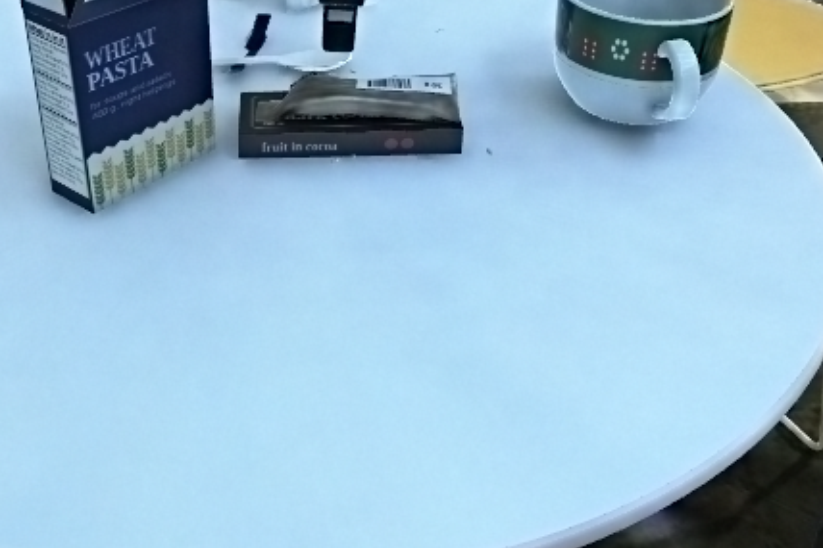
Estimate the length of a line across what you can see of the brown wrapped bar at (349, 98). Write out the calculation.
Actual size ≈ 12.0 cm
Endpoints: (283, 98), (457, 98)
Apparent size = 457 - 283 = 174 px
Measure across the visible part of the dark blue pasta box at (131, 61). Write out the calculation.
Actual size ≈ 11.7 cm
Endpoints: (34, 79), (211, 47)
Apparent size = √((211 - 34)² + (79 - 47)²) = 180 px
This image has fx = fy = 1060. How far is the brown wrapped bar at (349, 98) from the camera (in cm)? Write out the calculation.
Depth = focal length × actual size / apparent size = 1060 × 12.0 / 174 = 73.1 cm
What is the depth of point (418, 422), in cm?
51.0
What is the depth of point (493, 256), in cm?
62.6
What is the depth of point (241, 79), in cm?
83.2
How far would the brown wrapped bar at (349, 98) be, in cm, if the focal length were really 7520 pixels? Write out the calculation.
Depth = focal length × actual size / apparent size = 7520 × 12.0 / 174 = 518.6 cm
